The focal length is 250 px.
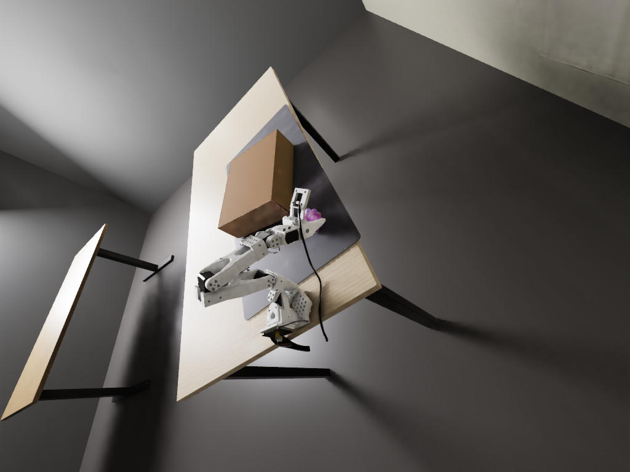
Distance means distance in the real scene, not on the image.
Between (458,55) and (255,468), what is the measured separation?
2.649 m

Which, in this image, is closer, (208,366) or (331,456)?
(208,366)

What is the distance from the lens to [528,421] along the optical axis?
2.654 ft

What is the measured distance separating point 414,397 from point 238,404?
42.72 inches

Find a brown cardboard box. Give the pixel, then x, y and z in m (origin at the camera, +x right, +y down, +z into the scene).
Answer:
[263,180], at (-0.157, -0.166, 0.761)

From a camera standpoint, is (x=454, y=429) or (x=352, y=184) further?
(x=352, y=184)

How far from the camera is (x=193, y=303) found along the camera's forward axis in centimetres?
89.7

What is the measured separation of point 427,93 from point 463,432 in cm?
176.8

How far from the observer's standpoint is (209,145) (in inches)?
58.14

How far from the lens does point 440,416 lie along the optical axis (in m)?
0.945

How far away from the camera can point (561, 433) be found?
0.760 meters

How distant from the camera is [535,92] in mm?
1202

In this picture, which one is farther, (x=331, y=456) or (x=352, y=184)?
(x=352, y=184)

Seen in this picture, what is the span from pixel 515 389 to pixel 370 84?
2083 mm

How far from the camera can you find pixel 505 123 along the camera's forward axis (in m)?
1.232

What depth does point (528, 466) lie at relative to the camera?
77.3cm

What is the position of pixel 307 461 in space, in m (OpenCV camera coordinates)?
(-0.036, 1.044, 1.169)

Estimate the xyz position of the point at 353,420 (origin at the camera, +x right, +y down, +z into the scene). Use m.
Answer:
(0.171, 0.817, 1.119)
